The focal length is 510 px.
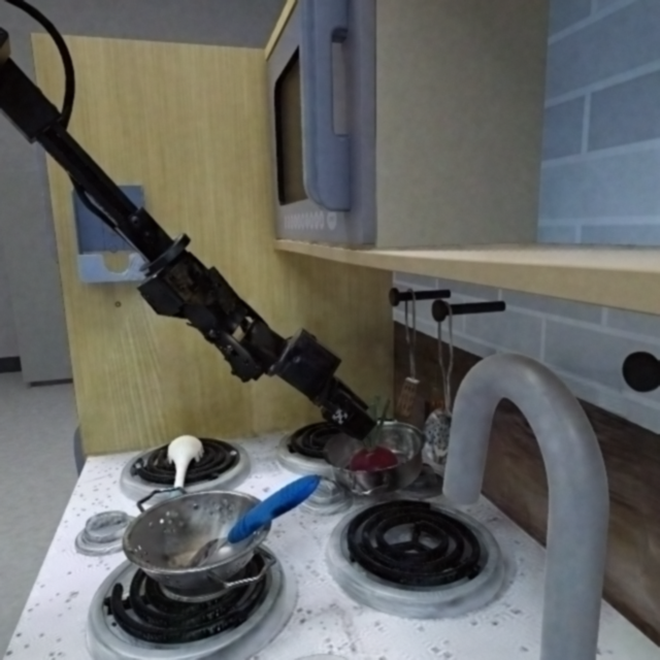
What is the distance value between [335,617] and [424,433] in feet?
0.567

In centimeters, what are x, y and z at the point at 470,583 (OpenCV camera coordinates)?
(9.7, 17.4, 35.2)

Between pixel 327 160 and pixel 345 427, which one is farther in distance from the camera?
pixel 345 427

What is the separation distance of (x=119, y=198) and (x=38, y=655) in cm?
31.3

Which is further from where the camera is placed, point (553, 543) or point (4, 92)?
point (4, 92)

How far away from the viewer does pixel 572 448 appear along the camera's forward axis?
171 mm

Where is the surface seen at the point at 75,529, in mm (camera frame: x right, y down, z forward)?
(-223, 175, 449)

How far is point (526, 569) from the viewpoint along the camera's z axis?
0.383m

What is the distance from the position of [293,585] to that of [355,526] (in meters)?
0.068

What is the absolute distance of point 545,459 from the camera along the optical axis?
0.179 metres

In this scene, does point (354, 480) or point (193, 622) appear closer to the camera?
point (193, 622)

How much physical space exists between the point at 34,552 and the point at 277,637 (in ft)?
4.624

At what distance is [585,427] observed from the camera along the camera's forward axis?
0.572ft

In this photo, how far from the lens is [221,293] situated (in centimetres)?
44.4

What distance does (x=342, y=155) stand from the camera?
320mm

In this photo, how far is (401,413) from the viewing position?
53.0 cm

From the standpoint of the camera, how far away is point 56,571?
39.3 cm
